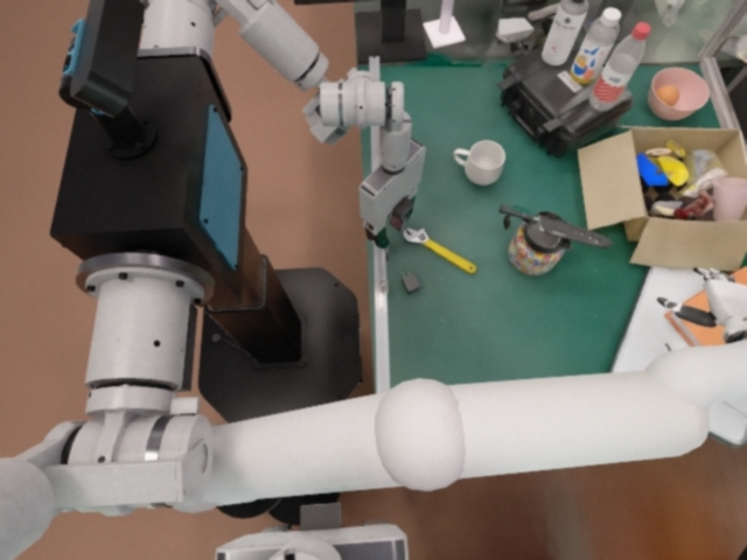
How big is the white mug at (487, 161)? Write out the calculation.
True size ~ 10.5 cm
Edge pixels: (464, 169), (505, 156)
Apparent size = sqrt((505 - 464)**2 + (169 - 156)**2) = 43 px
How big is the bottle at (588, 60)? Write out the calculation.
True size ~ 15.3 cm
Edge pixels: (578, 82), (606, 25)
Apparent size = sqrt((606 - 578)**2 + (82 - 25)**2) = 64 px
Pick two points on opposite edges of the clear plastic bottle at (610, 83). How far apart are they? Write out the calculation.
True size ~ 18.5 cm
Edge pixels: (597, 109), (636, 39)
Apparent size = sqrt((636 - 597)**2 + (109 - 39)**2) = 80 px
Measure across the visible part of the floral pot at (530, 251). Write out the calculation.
True size ~ 11.3 cm
Edge pixels: (512, 237), (556, 262)
Apparent size = sqrt((556 - 512)**2 + (262 - 237)**2) = 51 px
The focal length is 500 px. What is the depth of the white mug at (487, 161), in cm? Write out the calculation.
Depth = focal length * true size / apparent size = 500 * 10.5 / 43 = 122.1 cm
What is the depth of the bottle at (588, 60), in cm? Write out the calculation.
Depth = focal length * true size / apparent size = 500 * 15.3 / 64 = 119.5 cm
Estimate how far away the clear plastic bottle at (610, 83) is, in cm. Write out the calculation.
Depth = focal length * true size / apparent size = 500 * 18.5 / 80 = 115.6 cm
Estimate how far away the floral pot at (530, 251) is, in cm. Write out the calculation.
Depth = focal length * true size / apparent size = 500 * 11.3 / 51 = 110.8 cm
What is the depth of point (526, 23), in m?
1.473
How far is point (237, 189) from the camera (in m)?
0.888
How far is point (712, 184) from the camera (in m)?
1.215
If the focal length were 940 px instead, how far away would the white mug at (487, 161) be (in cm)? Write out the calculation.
Depth = focal length * true size / apparent size = 940 * 10.5 / 43 = 229.5 cm
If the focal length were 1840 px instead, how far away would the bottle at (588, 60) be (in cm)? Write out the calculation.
Depth = focal length * true size / apparent size = 1840 * 15.3 / 64 = 439.9 cm
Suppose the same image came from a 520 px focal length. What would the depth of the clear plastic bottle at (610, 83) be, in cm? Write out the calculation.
Depth = focal length * true size / apparent size = 520 * 18.5 / 80 = 120.2 cm
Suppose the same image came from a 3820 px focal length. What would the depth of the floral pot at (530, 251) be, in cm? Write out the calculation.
Depth = focal length * true size / apparent size = 3820 * 11.3 / 51 = 846.4 cm
